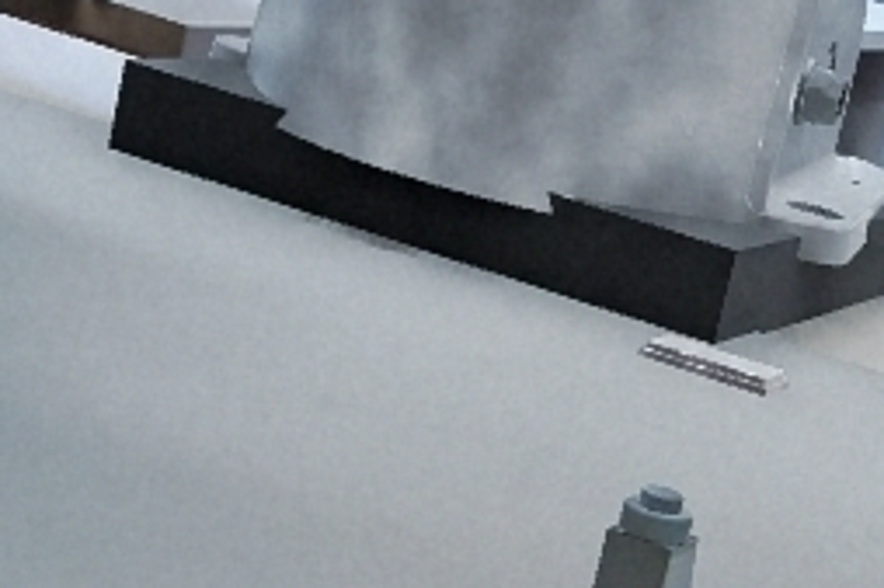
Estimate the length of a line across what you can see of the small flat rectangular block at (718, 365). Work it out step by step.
Actual size: about 3.4 cm
Opposite edges: (647, 341), (789, 389)
Size in the image = sqrt((789 - 647)^2 + (389 - 341)^2) = 150 px
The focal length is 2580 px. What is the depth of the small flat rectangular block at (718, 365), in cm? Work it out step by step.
Distance = focal length * actual size / size in the image = 2580 * 3.4 / 150 = 58.5 cm
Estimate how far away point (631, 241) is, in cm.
61.2
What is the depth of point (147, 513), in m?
0.391
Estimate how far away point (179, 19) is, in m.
1.025
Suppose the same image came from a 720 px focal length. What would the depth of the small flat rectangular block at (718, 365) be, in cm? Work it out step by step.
Distance = focal length * actual size / size in the image = 720 * 3.4 / 150 = 16.3 cm
